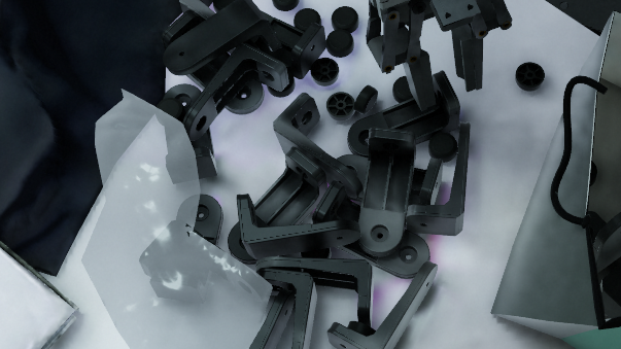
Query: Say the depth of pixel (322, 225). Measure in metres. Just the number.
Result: 0.898
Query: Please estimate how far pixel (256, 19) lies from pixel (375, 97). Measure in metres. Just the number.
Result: 0.111
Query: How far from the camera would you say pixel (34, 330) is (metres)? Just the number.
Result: 0.907
